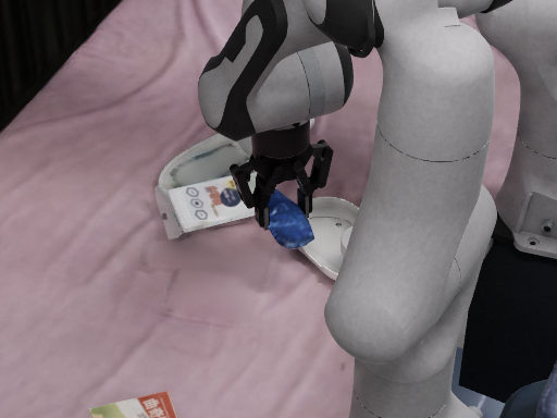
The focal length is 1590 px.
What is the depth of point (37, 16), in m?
2.883
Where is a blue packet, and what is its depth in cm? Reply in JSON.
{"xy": [295, 235], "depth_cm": 205.3}
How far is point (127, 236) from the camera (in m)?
2.162
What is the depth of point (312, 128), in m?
2.334
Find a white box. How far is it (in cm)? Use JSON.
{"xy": [184, 203], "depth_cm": 218.7}
